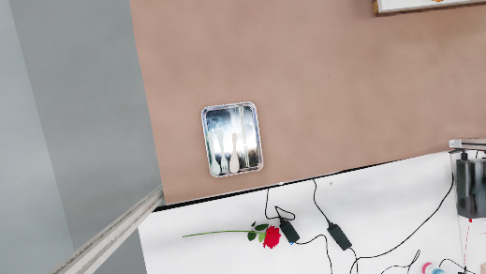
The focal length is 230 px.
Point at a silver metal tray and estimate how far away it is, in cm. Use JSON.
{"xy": [230, 121], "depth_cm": 83.3}
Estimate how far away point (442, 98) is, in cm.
95.3
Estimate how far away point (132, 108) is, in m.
1.457
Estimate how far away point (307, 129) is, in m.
0.878
